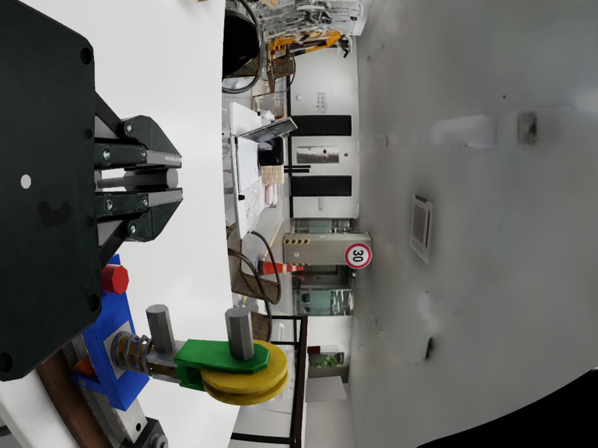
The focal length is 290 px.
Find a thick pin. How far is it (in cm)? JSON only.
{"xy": [238, 335], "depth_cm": 15.4}
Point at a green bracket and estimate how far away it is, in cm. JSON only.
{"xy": [188, 352], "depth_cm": 16.2}
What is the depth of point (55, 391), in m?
0.140
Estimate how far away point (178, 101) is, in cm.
40.8
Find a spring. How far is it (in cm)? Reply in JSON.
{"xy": [131, 366], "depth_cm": 15.7}
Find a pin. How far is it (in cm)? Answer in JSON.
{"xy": [156, 317], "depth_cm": 15.7}
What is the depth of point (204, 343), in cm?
17.4
